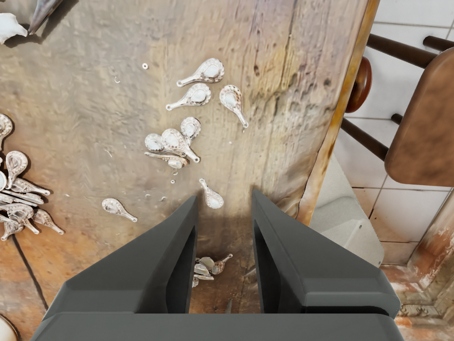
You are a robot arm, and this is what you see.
The TCP must translate sideways to align with the point at [1, 26], by 8.8 cm to the left.
Lining up the fingers on the point at [79, 82] means moving them 6.8 cm to the left and 5.2 cm up.
With respect to the gripper tips, the lateral displacement of the point at [183, 57] is 1.9 cm to the left.
